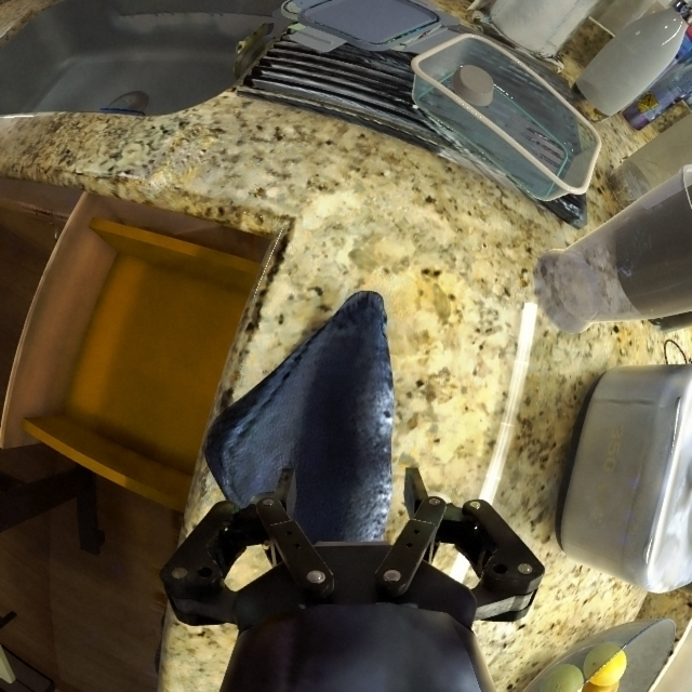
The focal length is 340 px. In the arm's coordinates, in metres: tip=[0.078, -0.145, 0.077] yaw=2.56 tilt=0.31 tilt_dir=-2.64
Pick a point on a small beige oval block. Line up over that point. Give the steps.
Small beige oval block: pixel (471, 79)
Going straight down, the gripper lands at: (346, 470)
Error right in the picture ≈ 0.144 m
Error up in the picture ≈ 0.384 m
Picture right, in the arm's axes = (cos(yaw), sin(yaw)) = (cos(2.56), sin(2.56)) = (-0.836, 0.549)
Picture up, in the arm's axes = (-sin(yaw), cos(yaw)) = (-0.549, -0.836)
Move = error right * picture right + error up * picture up = 0.144 * (-0.836, 0.549) + 0.384 * (-0.549, -0.836) = (-0.331, -0.242) m
Target = tip + move = (0.078, -0.145) + (-0.331, -0.242) = (-0.253, -0.387) m
Length of the move = sqrt((-0.331)^2 + (-0.242)^2) = 0.410 m
Lined up before moving (within 0.02 m)? 0.410 >= 0.02, so no
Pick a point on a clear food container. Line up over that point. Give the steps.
Clear food container: pixel (515, 89)
Going straight down, the gripper lands at: (346, 470)
Error right in the picture ≈ 0.208 m
Error up in the picture ≈ 0.396 m
Picture right, in the arm's axes = (cos(yaw), sin(yaw)) = (cos(2.56), sin(2.56)) = (-0.836, 0.549)
Picture up, in the arm's axes = (-sin(yaw), cos(yaw)) = (-0.549, -0.836)
Move = error right * picture right + error up * picture up = 0.208 * (-0.836, 0.549) + 0.396 * (-0.549, -0.836) = (-0.391, -0.217) m
Target = tip + move = (0.078, -0.145) + (-0.391, -0.217) = (-0.313, -0.362) m
Length of the move = sqrt((-0.391)^2 + (-0.217)^2) = 0.447 m
Lined up before moving (within 0.02 m)? 0.447 >= 0.02, so no
